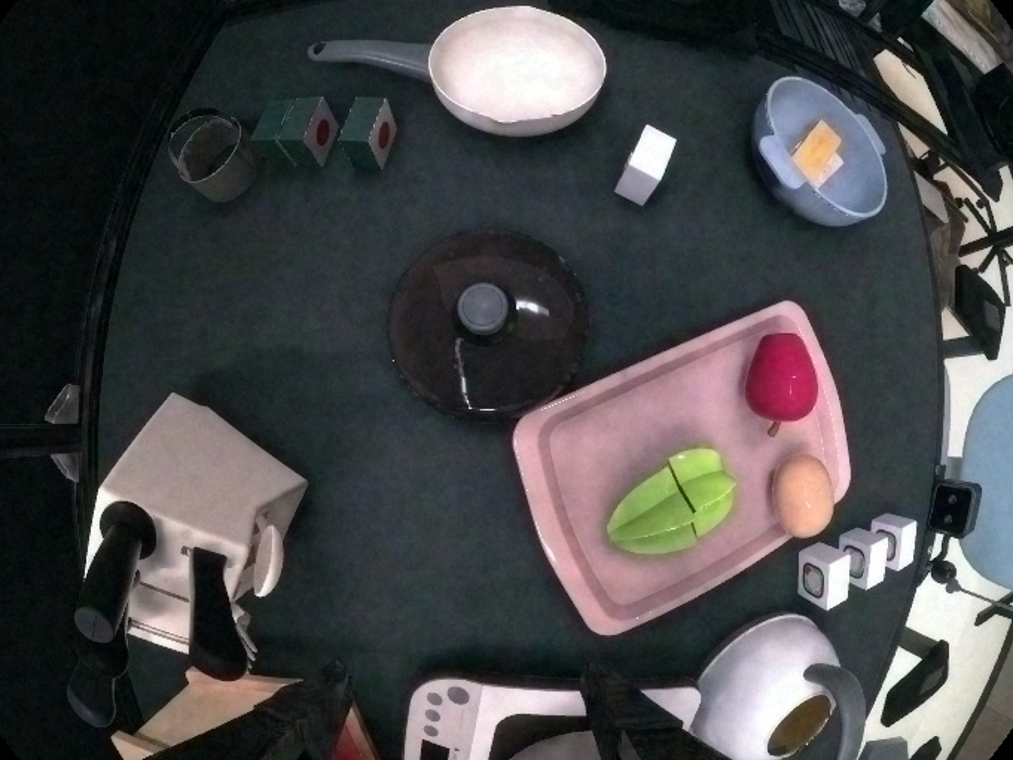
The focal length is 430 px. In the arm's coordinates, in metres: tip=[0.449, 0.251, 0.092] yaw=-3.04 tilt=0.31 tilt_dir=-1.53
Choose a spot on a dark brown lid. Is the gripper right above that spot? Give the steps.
Dark brown lid: pixel (493, 365)
Spot straight below the gripper: (482, 528)
Error right in the image ≈ 0.006 m
Error up in the image ≈ 0.093 m
Image right, in the arm's axes = (cos(yaw), sin(yaw)) = (cos(-3.04), sin(-3.04)) = (-0.995, -0.101)
Image up, in the arm's axes = (-sin(yaw), cos(yaw)) = (0.101, -0.995)
Move = error right × image right + error up × image up = 0.006 × (-0.995, -0.101) + 0.093 × (0.101, -0.995) = (0.003, -0.093) m
Target = tip + move = (0.449, 0.251) + (0.003, -0.093) = (0.452, 0.158) m
Distance to move = √(0.003² + (-0.093)²) = 0.093 m
Lined up (within 0.02 m)? 0.093 ≥ 0.02, so no
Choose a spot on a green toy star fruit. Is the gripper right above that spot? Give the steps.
Green toy star fruit: pixel (670, 503)
Spot straight below the gripper: (482, 528)
Error right in the image ≈ 0.097 m
Error up in the image ≈ 0.020 m
Image right, in the arm's axes = (cos(yaw), sin(yaw)) = (cos(-3.04), sin(-3.04)) = (-0.995, -0.101)
Image up, in the arm's axes = (-sin(yaw), cos(yaw)) = (0.101, -0.995)
Move = error right × image right + error up × image up = 0.097 × (-0.995, -0.101) + 0.020 × (0.101, -0.995) = (-0.094, -0.030) m
Target = tip + move = (0.449, 0.251) + (-0.094, -0.030) = (0.355, 0.221) m
Distance to move = √((-0.094)² + (-0.030)²) = 0.099 m
Lined up (within 0.02 m)? 0.099 ≥ 0.02, so no
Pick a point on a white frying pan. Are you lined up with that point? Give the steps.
White frying pan: pixel (487, 81)
Spot straight below the gripper: (482, 528)
Error right in the image ≈ 0.000 m
Error up in the image ≈ 0.298 m
Image right, in the arm's axes = (cos(yaw), sin(yaw)) = (cos(-3.04), sin(-3.04)) = (-0.995, -0.101)
Image up, in the arm's axes = (-sin(yaw), cos(yaw)) = (0.101, -0.995)
Move = error right × image right + error up × image up = 0.000 × (-0.995, -0.101) + 0.298 × (0.101, -0.995) = (0.030, -0.297) m
Target = tip + move = (0.449, 0.251) + (0.030, -0.297) = (0.479, -0.046) m
Distance to move = √(0.030² + (-0.297)²) = 0.299 m
Lined up (within 0.02 m)? 0.299 ≥ 0.02, so no
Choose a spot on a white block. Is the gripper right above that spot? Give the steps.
White block: pixel (859, 546)
Spot straight below the gripper: (482, 528)
Error right in the image ≈ 0.268 m
Error up in the image ≈ -0.034 m
Image right, in the arm's axes = (cos(yaw), sin(yaw)) = (cos(-3.04), sin(-3.04)) = (-0.995, -0.101)
Image up, in the arm's axes = (-sin(yaw), cos(yaw)) = (0.101, -0.995)
Move = error right × image right + error up × image up = 0.268 × (-0.995, -0.101) + (-0.034) × (0.101, -0.995) = (-0.270, 0.007) m
Target = tip + move = (0.449, 0.251) + (-0.270, 0.007) = (0.179, 0.258) m
Distance to move = √((-0.270)² + 0.007²) = 0.270 m
Lined up (within 0.02 m)? 0.270 ≥ 0.02, so no
